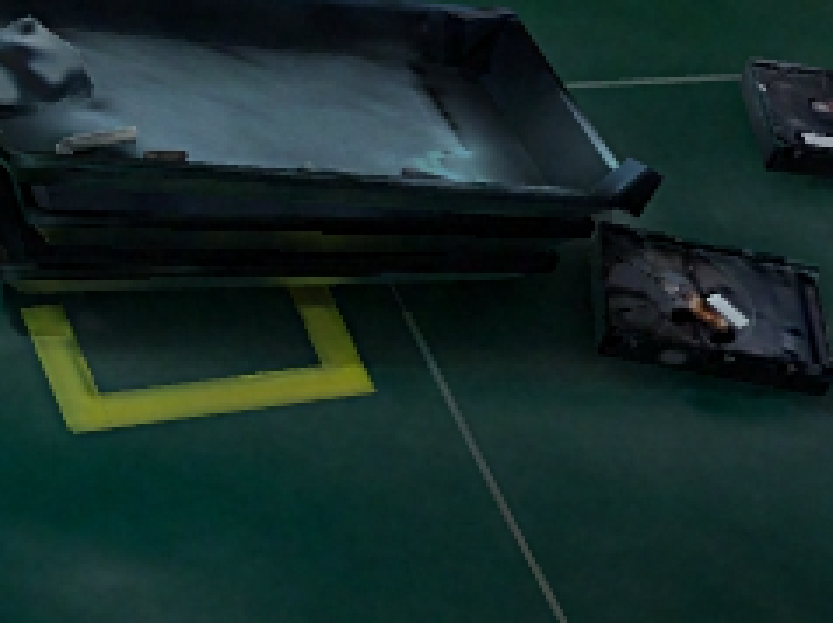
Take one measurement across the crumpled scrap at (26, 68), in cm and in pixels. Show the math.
Physical span ≈ 5.1 cm
Edge pixels: (19, 21), (33, 104)
Span in the image = √((33 − 19)² + (104 − 21)²) = 84 px
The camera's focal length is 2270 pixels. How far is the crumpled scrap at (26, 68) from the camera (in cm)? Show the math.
Depth = focal length × physical span ÷ span in the image = 2270 × 5.1 ÷ 84 = 137.8 cm
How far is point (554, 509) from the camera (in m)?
1.276
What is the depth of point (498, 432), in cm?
131.5
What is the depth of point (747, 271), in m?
1.447
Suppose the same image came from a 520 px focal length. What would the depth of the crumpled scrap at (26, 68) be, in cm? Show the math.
Depth = focal length × physical span ÷ span in the image = 520 × 5.1 ÷ 84 = 31.6 cm
